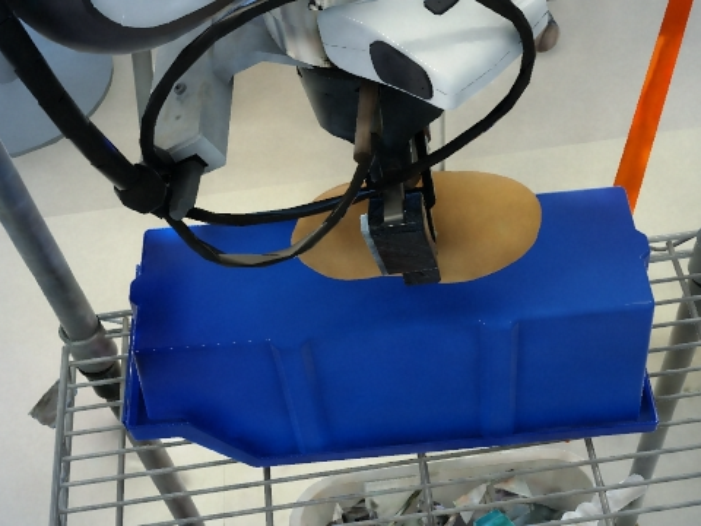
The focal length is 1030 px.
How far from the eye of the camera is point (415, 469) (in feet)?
3.998

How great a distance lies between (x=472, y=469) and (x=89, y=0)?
0.954 meters

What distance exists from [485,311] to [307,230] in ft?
0.416

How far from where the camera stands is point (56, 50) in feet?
6.764

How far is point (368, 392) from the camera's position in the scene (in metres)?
0.679

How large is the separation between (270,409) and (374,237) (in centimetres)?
22.9

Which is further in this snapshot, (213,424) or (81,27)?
(213,424)

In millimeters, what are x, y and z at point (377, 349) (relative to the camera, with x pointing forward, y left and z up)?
(643, -17, -54)

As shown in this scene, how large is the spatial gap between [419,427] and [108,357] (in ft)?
0.823

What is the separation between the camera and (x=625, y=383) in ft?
2.243

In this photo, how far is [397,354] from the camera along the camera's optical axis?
0.648m

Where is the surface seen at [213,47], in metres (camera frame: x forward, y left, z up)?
(0.472, 0.062, 0.098)

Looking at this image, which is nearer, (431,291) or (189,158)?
(189,158)

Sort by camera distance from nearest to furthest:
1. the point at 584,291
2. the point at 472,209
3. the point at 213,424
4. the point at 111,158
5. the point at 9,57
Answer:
the point at 9,57
the point at 111,158
the point at 472,209
the point at 584,291
the point at 213,424

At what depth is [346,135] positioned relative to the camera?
497 millimetres

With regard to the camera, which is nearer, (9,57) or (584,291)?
(9,57)

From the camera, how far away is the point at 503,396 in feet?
2.229

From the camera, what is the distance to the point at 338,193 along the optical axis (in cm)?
58.5

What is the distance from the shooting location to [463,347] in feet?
2.114

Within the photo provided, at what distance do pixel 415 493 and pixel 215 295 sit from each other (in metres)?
0.612

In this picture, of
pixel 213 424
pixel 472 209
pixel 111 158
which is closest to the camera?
pixel 111 158

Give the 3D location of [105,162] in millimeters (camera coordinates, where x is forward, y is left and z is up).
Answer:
(404, 95, 39)

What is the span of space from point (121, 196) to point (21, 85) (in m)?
1.694
